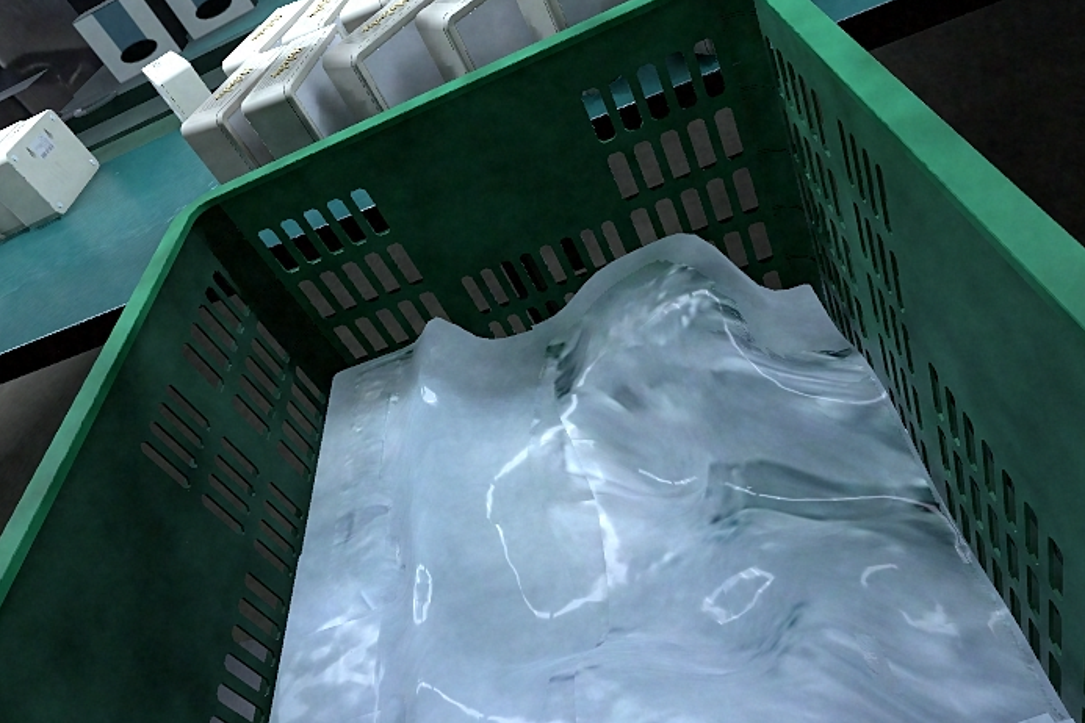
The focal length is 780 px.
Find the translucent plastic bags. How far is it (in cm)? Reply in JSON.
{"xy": [727, 376], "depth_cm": 57.9}
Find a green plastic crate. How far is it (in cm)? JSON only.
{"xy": [977, 294], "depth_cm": 32.1}
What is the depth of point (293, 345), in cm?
70.7
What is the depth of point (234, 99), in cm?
70.6
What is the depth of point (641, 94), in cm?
59.2
